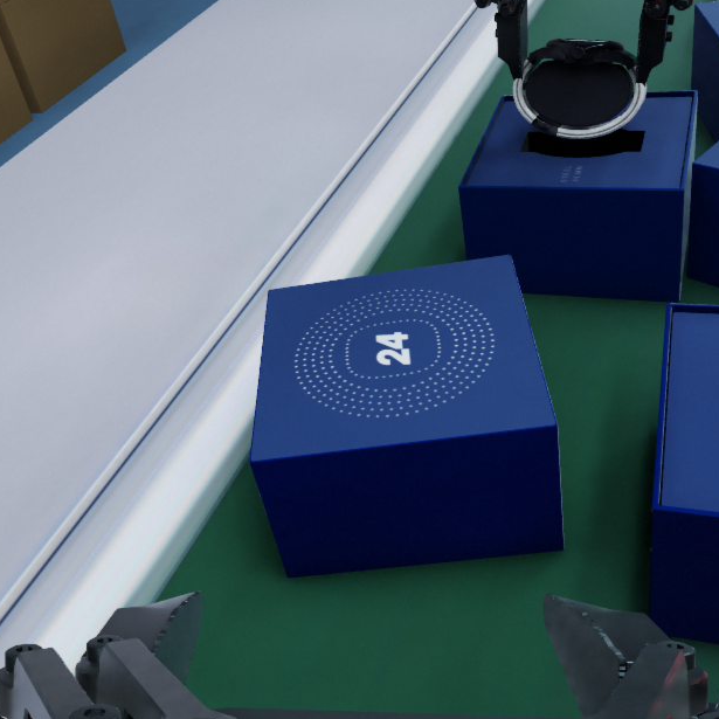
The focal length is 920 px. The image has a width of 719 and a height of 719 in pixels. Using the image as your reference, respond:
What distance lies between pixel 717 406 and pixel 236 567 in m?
0.224

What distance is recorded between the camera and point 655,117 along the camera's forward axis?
0.563m

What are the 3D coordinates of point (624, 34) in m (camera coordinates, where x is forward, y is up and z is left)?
(0.845, 0.297, -0.242)

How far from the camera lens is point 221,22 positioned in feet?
3.514

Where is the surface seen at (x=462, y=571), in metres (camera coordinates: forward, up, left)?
(0.418, -0.093, -0.045)

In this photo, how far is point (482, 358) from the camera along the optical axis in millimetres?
409

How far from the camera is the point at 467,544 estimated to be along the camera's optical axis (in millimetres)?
414

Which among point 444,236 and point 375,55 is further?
point 375,55

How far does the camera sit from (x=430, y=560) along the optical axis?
421mm

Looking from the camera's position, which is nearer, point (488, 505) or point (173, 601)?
point (173, 601)

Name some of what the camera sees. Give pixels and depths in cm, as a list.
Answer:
- watch (606, 90): 52.6 cm
- blue lid (345, 479): 38.8 cm

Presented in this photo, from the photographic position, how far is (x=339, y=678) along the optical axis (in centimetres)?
38.7

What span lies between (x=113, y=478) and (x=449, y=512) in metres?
0.190

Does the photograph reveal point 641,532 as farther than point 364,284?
No

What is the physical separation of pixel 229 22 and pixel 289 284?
1.928 ft

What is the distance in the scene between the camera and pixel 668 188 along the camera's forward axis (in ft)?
1.618

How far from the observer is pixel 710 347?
398 millimetres

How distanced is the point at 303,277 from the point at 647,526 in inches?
10.94
